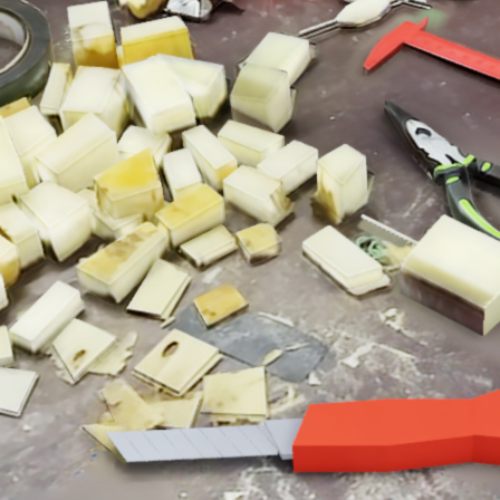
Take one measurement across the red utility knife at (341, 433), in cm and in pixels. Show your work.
Actual size ≈ 3.2 cm
Endpoints: (340, 401), (343, 471)
Size in the image = √((343 - 340)² + (471 - 401)²) = 70 px
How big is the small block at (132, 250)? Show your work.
Actual size ≈ 5.0 cm
Endpoints: (87, 291), (158, 229)
Size in the image = √((158 - 87)² + (291 - 229)²) = 94 px
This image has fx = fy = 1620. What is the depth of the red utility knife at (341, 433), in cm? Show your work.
Depth = focal length × actual size / size in the image = 1620 × 3.2 / 70 = 74.1 cm
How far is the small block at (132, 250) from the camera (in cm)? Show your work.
Depth = focal length × actual size / size in the image = 1620 × 5.0 / 94 = 86.2 cm
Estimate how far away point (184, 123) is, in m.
0.94
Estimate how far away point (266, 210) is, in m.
0.88
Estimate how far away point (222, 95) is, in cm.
97.4
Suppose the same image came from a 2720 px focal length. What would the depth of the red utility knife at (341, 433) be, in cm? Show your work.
Depth = focal length × actual size / size in the image = 2720 × 3.2 / 70 = 124.3 cm
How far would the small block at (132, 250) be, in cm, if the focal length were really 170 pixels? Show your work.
Depth = focal length × actual size / size in the image = 170 × 5.0 / 94 = 9.0 cm
